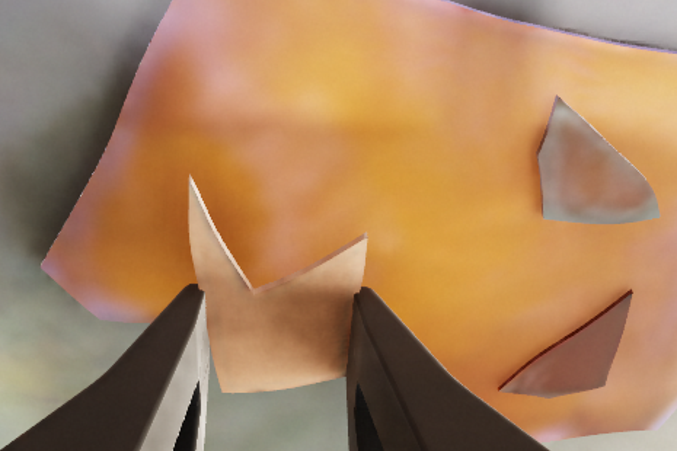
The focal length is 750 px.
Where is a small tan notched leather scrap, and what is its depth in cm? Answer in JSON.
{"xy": [256, 333], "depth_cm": 11.3}
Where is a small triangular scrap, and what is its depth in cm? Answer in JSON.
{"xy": [591, 182], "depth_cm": 12.0}
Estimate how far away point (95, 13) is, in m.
0.107
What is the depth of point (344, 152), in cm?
11.7
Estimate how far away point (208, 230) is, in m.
0.102
